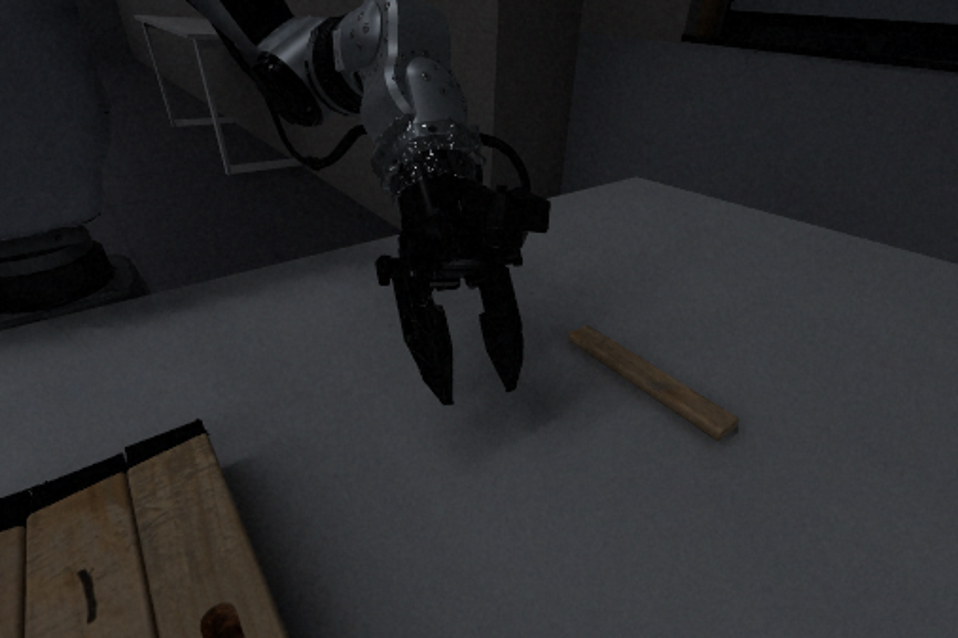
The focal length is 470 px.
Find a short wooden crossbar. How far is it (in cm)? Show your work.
Location: (688, 400)
Endpoints: (571, 331), (731, 431)
Apparent span = √((731 - 571)² + (431 - 331)²) = 189 px
Real span ≈ 13.9 cm
Depth = focal length × real span / apparent span = 470 × 13.9 / 189 = 34.6 cm
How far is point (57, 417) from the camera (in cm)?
30.0
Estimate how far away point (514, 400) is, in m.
0.335
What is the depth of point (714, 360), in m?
0.388
